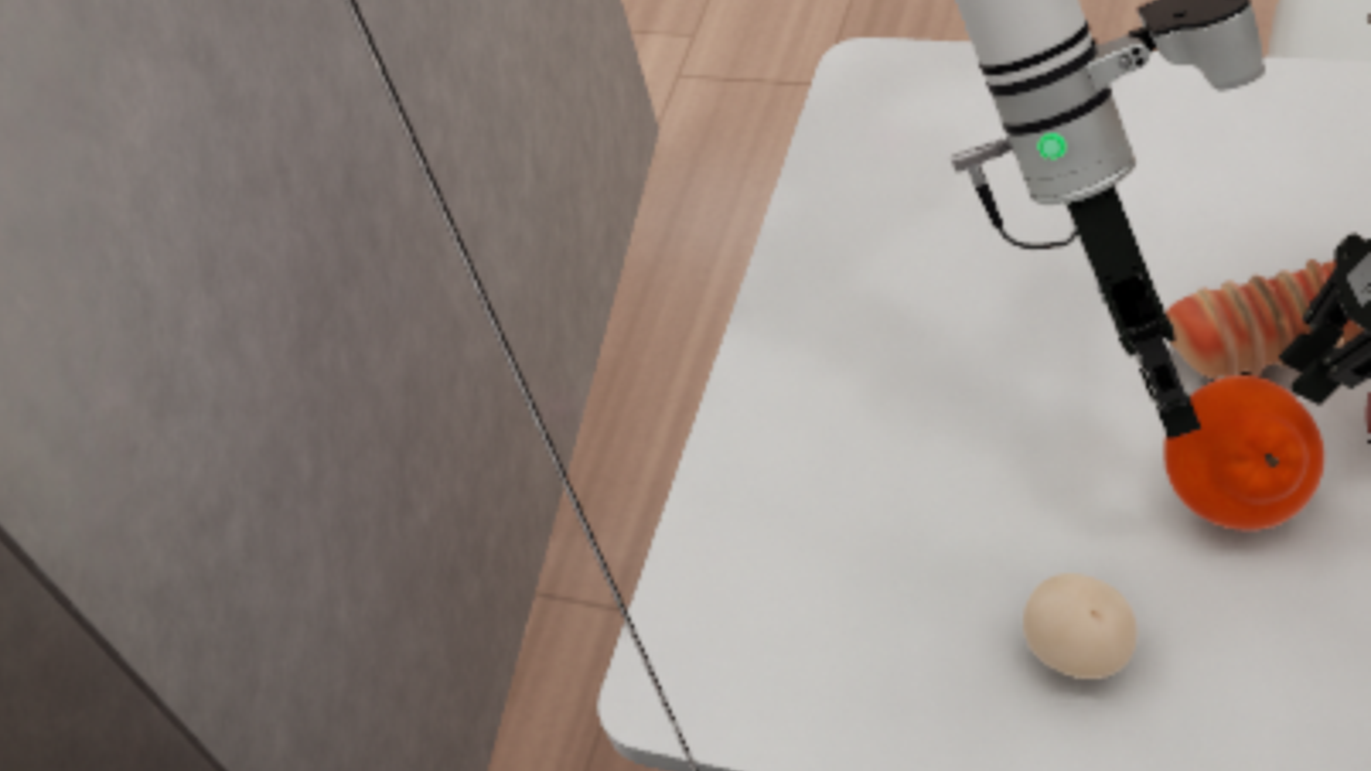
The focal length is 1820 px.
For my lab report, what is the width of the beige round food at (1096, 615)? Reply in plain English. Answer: Close to 60 millimetres.
